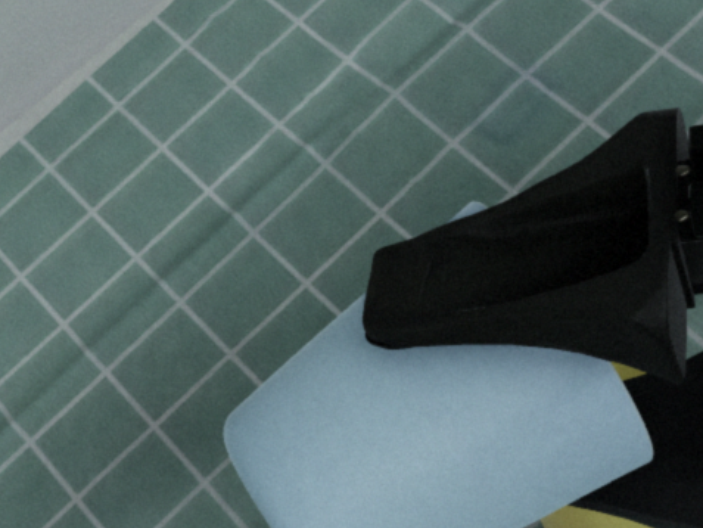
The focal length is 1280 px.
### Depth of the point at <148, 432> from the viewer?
0.572 m.

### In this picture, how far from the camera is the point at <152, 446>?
0.568 m.

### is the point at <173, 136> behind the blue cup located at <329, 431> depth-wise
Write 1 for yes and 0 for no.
1

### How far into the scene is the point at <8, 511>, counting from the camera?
0.573 m.

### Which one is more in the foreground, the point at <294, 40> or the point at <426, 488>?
The point at <426, 488>.

